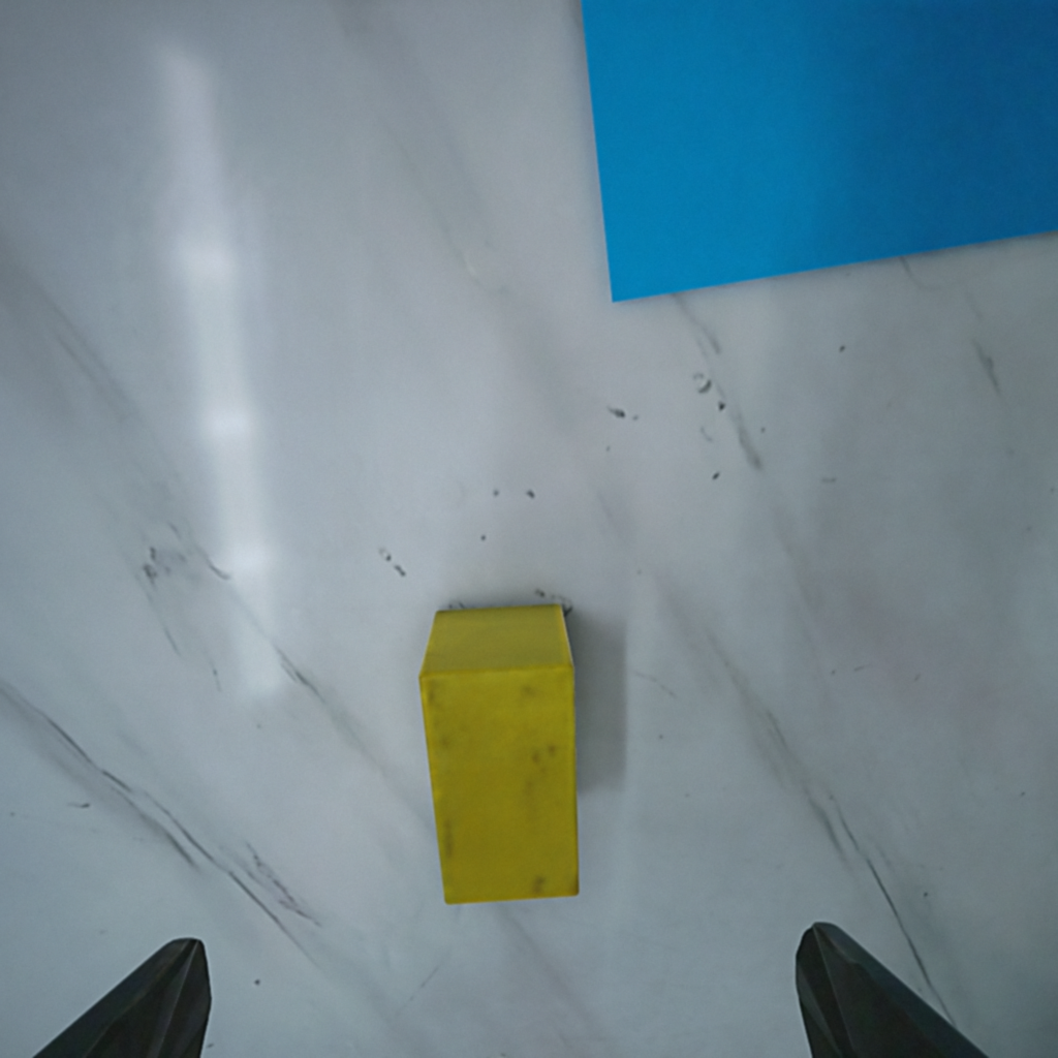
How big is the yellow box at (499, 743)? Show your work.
Actual size ≈ 6.3 cm
Edges: (492, 607), (509, 900)
Size in pixels = √((509 − 492)² + (900 − 607)²) = 293 px
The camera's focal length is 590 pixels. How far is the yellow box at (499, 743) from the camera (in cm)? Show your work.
Distance from the camera = focal length × actual size / size in pixels = 590 × 6.3 / 293 = 12.7 cm
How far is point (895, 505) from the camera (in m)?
0.136
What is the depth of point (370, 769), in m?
0.152
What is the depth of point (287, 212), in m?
0.113
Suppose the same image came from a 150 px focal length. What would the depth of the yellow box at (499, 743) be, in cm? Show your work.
Distance from the camera = focal length × actual size / size in pixels = 150 × 6.3 / 293 = 3.2 cm
